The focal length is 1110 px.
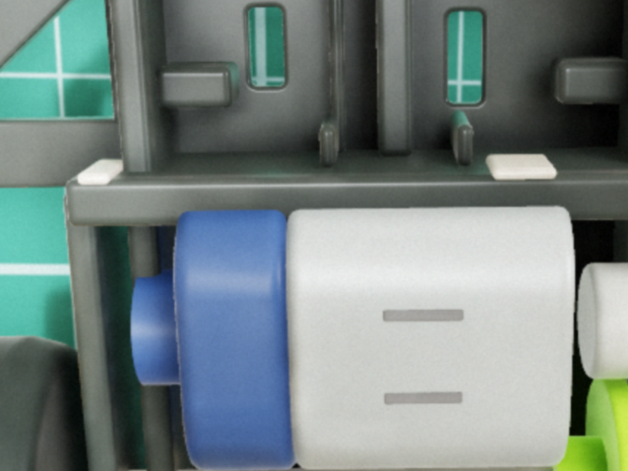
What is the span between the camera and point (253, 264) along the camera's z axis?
0.241ft

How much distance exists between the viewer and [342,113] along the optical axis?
0.08 m

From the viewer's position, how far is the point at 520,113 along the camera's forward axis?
8.4cm

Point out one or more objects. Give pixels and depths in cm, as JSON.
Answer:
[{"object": "black toy car chassis", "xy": [392, 291], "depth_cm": 7.3}]

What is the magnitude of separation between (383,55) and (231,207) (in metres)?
0.02

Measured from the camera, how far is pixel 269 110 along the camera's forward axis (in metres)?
0.09

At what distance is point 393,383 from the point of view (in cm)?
7.5

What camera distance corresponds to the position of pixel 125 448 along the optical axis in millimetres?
85

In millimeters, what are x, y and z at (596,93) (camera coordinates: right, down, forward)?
(20, -10, 79)

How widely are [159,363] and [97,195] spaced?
13 mm

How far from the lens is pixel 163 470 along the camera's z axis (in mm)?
84

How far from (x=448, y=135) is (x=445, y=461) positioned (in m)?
0.03

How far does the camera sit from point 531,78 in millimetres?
84

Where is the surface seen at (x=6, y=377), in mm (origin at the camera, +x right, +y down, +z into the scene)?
(-22, 10, 80)
